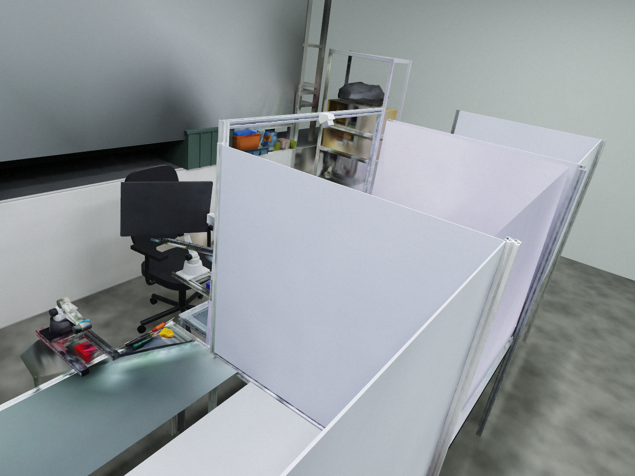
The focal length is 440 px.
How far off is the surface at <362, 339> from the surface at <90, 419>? 1.02 metres.
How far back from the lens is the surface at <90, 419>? 1.58 metres.
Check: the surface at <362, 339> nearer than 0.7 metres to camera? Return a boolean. False
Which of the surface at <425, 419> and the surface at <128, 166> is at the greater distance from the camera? The surface at <128, 166>.
